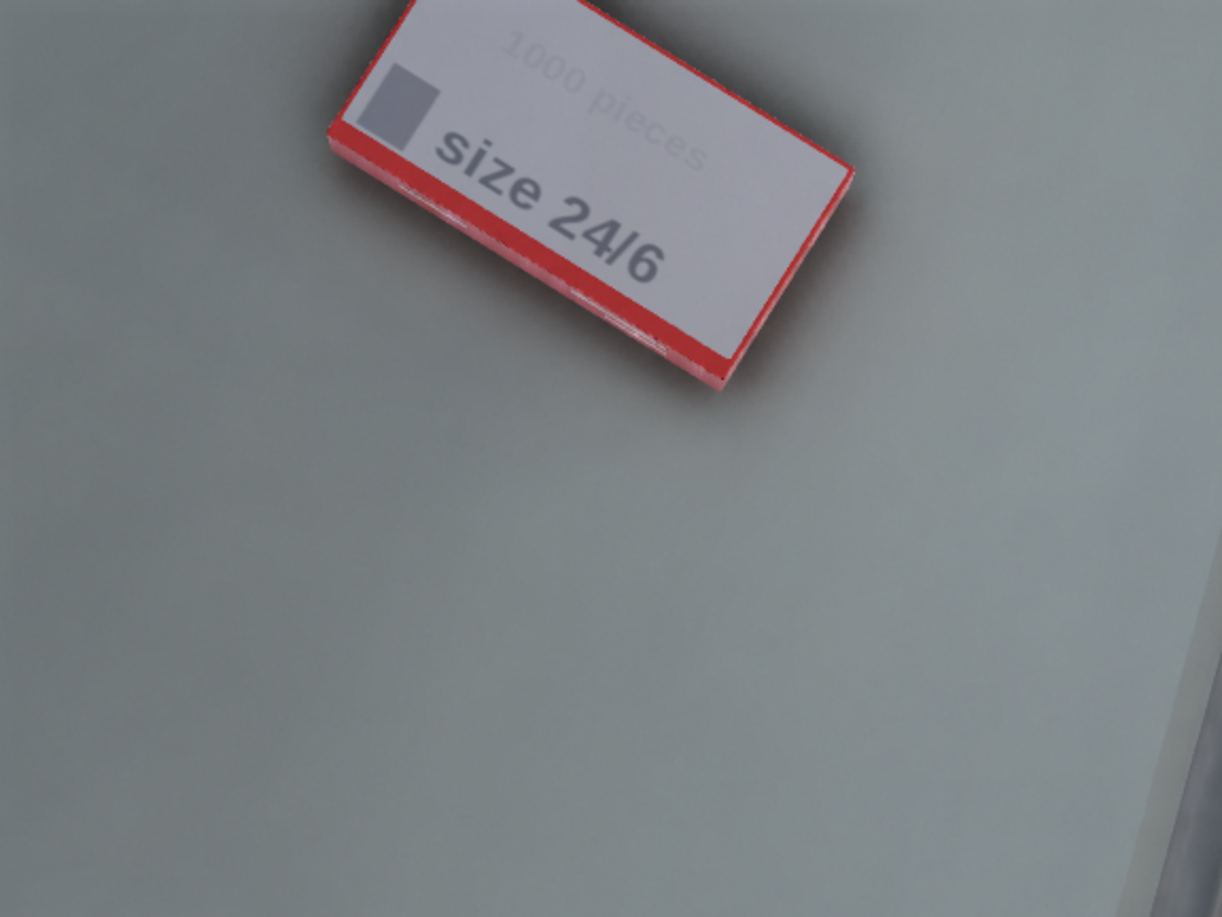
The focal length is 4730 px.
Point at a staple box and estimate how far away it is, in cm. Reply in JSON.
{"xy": [656, 213], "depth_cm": 70.0}
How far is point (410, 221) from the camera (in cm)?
71.2
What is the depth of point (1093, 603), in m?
0.711
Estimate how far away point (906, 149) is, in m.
0.718
